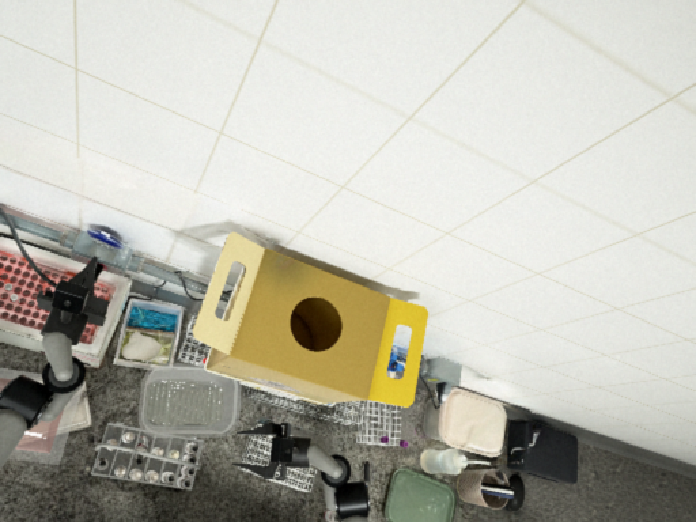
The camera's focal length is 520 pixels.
dist point (422, 458) to the cream bin lid at (475, 412)? (in m)
Straight line: 0.20 m.

Report the depth value at the cream bin lid at (475, 412). (in m)
The camera is 1.39 m from the cream bin lid at (475, 412).

Am I right that point (125, 420) is closer to the camera than point (502, 435), or not?
Yes

Which is nearest the camera out of point (264, 509) and the beige basket at (496, 476)?
Should be point (264, 509).

